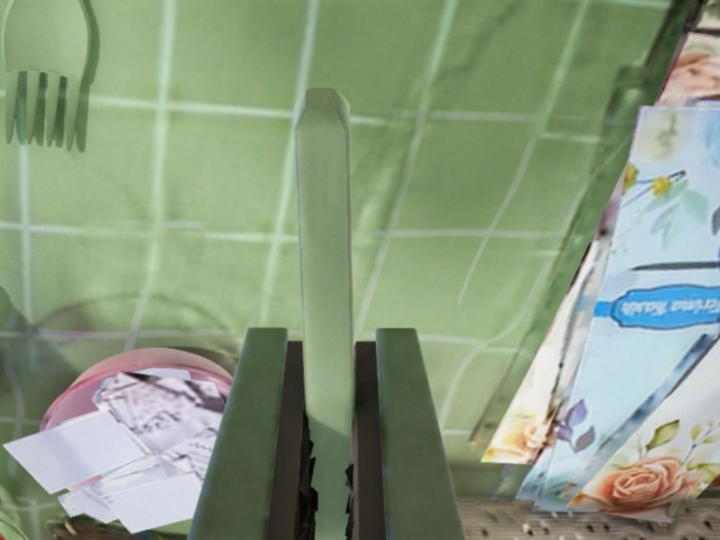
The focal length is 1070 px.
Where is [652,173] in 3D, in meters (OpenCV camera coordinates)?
(0.095, -0.031, 0.350)

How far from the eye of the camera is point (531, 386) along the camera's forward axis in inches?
16.53

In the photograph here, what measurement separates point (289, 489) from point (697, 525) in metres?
0.447

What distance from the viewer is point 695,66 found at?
332 mm

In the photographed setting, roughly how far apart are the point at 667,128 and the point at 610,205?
3.5cm

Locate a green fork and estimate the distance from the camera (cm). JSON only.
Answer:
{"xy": [50, 27], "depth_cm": 30.0}

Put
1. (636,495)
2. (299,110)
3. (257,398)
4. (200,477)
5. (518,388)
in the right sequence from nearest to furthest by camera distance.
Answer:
(299,110) → (257,398) → (200,477) → (518,388) → (636,495)

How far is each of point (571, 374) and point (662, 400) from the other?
1.40 inches

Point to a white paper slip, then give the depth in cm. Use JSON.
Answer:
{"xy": [48, 456], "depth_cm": 37.7}

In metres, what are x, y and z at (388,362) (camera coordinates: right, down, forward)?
(0.003, 0.009, 0.100)

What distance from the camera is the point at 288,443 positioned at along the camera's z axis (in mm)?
88

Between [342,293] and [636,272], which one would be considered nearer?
[342,293]

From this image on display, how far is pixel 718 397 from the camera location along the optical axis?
16.50 inches

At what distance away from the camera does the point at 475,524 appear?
46.6cm

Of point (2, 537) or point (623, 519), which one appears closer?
point (2, 537)

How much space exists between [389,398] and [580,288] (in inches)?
11.95

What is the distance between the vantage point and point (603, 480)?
0.443 meters

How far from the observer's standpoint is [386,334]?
10.5cm

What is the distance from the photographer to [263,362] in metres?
0.099
